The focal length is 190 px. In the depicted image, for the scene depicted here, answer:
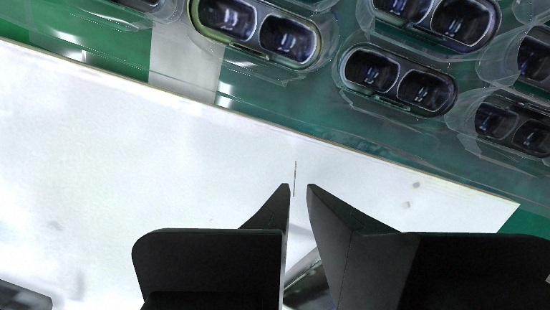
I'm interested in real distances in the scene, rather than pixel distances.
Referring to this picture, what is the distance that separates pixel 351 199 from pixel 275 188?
0.171 ft

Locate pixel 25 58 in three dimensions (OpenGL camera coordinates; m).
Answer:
(-0.134, 0.052, -0.099)

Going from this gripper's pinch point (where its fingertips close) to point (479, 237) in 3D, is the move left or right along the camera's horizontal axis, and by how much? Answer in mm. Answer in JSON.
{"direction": "right", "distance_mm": 25}

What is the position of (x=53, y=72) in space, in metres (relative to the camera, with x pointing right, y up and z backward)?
(-0.121, 0.045, -0.101)

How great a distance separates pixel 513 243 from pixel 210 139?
0.386 ft

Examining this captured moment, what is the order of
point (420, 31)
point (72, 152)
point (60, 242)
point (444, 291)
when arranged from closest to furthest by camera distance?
1. point (444, 291)
2. point (420, 31)
3. point (72, 152)
4. point (60, 242)

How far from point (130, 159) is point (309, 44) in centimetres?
12.6

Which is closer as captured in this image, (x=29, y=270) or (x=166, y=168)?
(x=166, y=168)

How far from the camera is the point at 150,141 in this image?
0.371 feet

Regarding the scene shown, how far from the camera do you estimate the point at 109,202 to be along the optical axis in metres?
0.127

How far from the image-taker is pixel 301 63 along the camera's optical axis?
9.4cm

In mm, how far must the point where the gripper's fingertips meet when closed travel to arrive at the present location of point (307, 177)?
15

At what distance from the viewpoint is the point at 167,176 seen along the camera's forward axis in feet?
0.396

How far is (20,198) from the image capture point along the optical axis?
0.415 feet

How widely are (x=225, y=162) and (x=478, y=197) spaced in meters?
0.170

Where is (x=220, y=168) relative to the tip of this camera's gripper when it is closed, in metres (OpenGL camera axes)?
(-0.048, 0.013, -0.009)

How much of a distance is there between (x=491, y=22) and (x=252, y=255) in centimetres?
14.5

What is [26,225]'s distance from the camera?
13.4 centimetres

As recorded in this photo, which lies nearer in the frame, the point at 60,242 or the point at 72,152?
the point at 72,152

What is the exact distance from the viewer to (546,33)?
89mm

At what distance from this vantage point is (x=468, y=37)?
0.093 m

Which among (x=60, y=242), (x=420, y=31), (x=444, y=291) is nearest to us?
(x=444, y=291)

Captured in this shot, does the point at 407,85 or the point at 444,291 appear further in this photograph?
the point at 407,85

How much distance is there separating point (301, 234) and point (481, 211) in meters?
0.126

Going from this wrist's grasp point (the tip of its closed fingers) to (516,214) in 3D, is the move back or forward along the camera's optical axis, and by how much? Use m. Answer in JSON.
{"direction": "forward", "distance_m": 0.033}

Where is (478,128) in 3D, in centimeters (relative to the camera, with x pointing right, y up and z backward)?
(12.0, 1.6, -11.0)

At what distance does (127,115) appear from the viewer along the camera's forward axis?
0.108m
